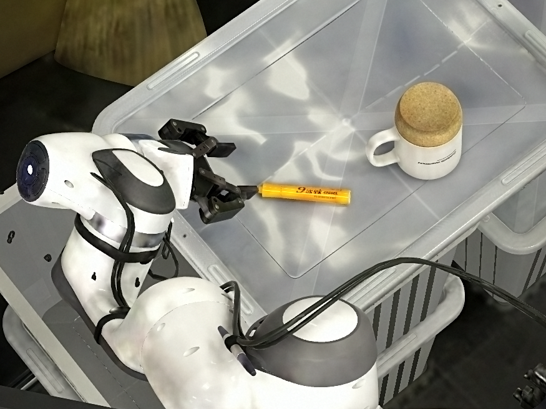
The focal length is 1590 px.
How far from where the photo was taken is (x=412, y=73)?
7.119 ft

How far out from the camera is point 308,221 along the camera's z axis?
207.7 cm

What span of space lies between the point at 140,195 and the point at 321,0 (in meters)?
0.619

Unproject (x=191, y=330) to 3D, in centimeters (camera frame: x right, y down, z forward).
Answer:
(-7.7, 11.9, 149.6)

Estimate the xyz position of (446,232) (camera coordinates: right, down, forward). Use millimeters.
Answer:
(224, 36, 2044)

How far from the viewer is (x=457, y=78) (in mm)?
2162

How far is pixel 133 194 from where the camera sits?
1712 millimetres

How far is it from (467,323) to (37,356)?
751 mm

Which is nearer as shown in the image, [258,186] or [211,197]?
[211,197]

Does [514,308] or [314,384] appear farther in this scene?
[514,308]

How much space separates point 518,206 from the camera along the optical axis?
2423 millimetres

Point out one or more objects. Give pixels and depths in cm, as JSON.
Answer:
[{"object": "white mug", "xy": [428, 126], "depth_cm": 199.5}, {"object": "orange marker", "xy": [291, 191], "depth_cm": 208.0}]

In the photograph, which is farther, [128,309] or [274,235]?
[274,235]

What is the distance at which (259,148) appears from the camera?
2131 millimetres

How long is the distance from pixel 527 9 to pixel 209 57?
2.151 feet

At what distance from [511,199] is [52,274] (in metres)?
0.897

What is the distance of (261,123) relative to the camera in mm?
2147

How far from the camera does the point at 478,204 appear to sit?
2.058 m
